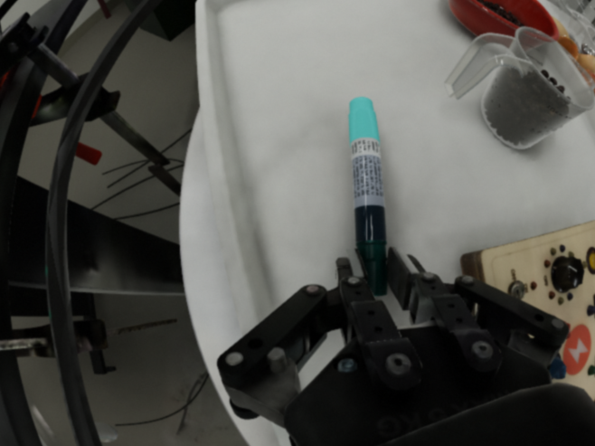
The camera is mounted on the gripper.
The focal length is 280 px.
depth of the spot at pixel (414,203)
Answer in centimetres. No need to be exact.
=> 19 cm
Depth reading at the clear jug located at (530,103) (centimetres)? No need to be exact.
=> 14 cm
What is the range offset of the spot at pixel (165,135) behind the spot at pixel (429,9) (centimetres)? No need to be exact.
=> 85 cm
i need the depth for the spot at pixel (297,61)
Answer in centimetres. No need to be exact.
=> 23 cm
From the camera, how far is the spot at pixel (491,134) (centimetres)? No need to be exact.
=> 20 cm
